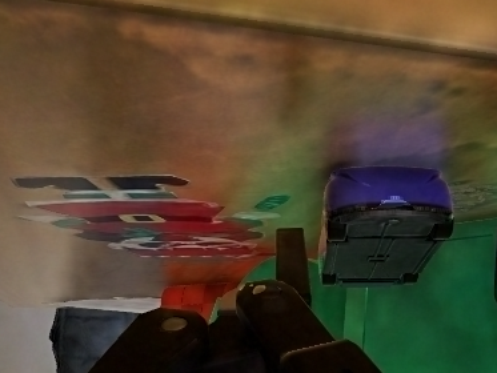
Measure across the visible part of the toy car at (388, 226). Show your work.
Actual size: about 3.3 cm
Edge pixels: (321, 226), (452, 226)
Size in pixels = 452 - 321 = 131 px
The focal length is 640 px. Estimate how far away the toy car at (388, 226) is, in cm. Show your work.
Distance = focal length * actual size / size in pixels = 640 * 3.3 / 131 = 16.1 cm
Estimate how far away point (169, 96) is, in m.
0.119
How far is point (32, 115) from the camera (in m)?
0.127
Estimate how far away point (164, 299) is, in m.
0.422
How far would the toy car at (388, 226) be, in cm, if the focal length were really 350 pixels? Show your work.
Distance = focal length * actual size / size in pixels = 350 * 3.3 / 131 = 8.8 cm
